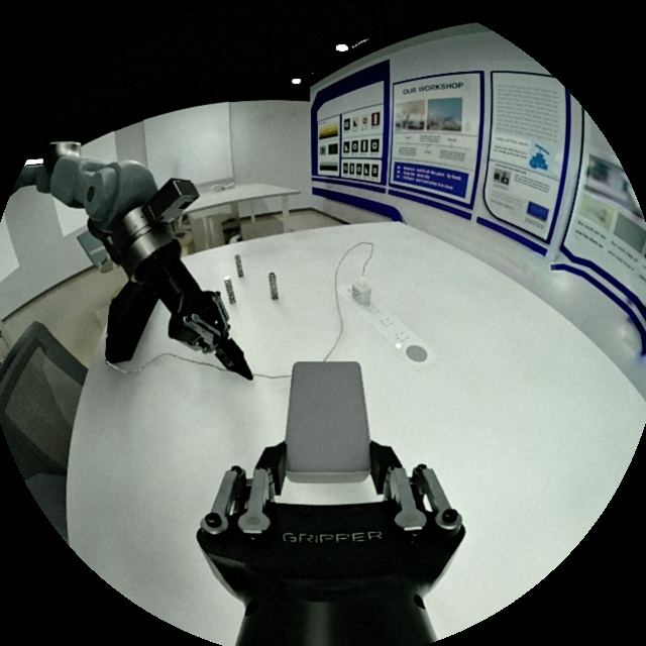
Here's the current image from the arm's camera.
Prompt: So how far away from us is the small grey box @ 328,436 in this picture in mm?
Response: approximately 144 mm

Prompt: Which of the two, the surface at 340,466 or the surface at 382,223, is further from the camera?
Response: the surface at 382,223

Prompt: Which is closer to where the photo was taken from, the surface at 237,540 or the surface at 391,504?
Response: the surface at 237,540

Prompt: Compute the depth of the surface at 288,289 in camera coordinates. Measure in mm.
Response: approximately 506 mm

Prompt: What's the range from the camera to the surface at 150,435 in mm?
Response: approximately 226 mm

